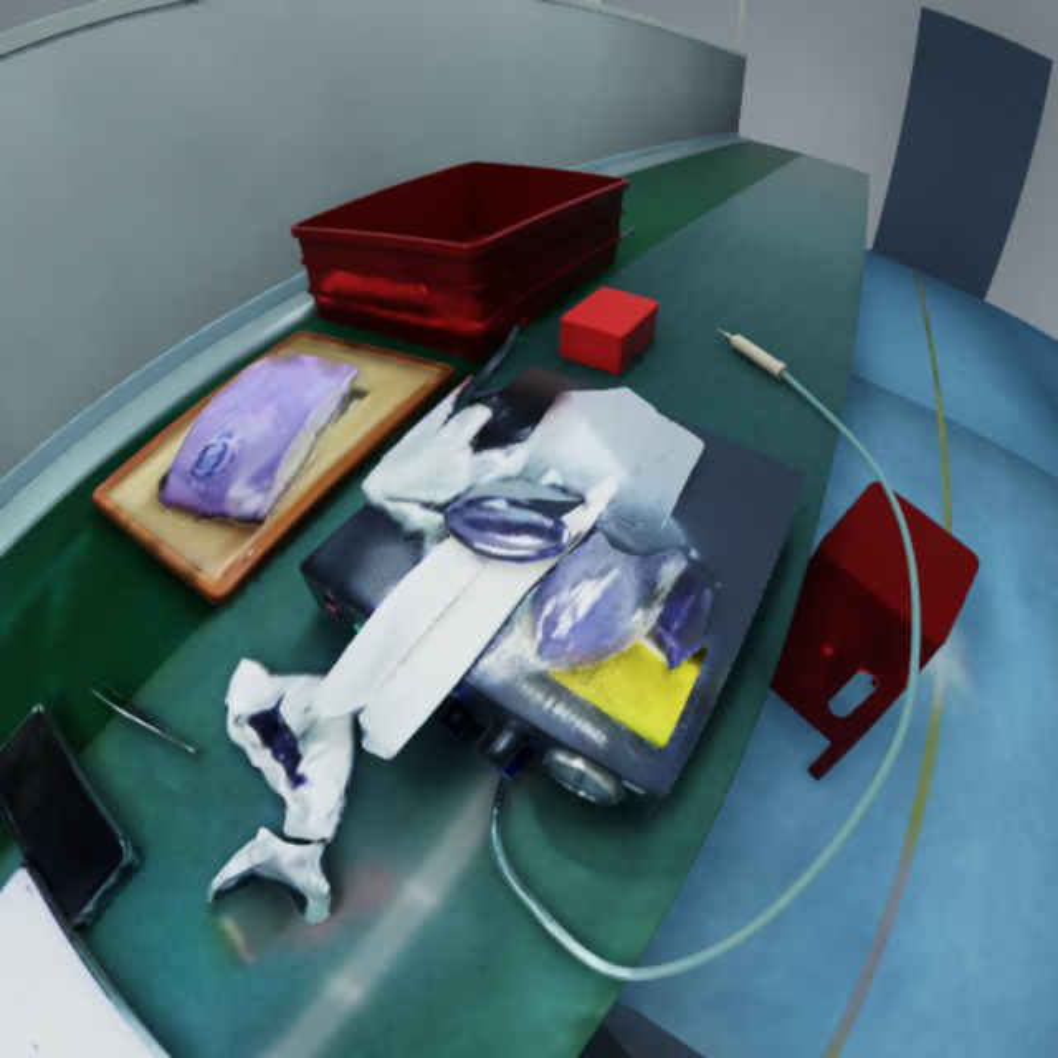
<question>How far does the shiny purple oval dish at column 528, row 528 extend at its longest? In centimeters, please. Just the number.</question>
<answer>7.2</answer>
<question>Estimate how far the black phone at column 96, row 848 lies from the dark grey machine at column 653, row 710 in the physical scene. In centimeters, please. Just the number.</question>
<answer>32.7</answer>
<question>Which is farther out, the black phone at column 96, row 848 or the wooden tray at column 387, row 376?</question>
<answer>wooden tray</answer>
